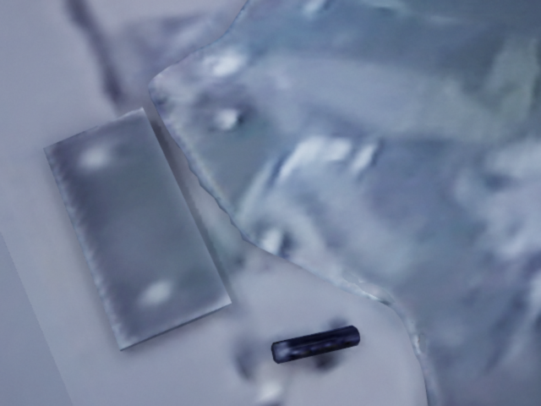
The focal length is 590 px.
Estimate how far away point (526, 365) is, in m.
0.165
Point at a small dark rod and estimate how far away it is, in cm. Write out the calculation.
Location: (346, 337)
Opposite edges: (272, 353), (360, 334)
Apparent size = √((360 - 272)² + (353 - 334)²) = 90 px
True size ≈ 2.4 cm
Distance from the camera = focal length × true size / apparent size = 590 × 2.4 / 90 = 15.7 cm
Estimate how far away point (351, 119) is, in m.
0.181
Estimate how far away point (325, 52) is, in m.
0.188
